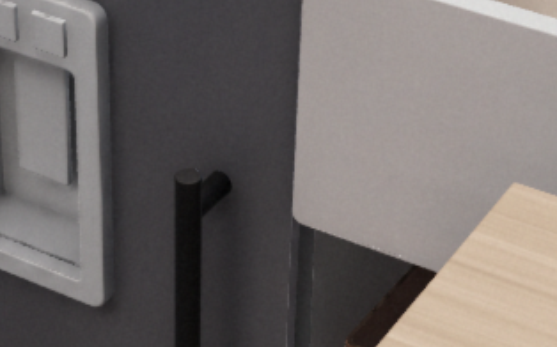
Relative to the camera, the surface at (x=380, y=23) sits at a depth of 89.0 cm.
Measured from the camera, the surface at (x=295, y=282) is 101.3 cm away.
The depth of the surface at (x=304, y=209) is 96.9 cm.
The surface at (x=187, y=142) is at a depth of 99.5 cm.
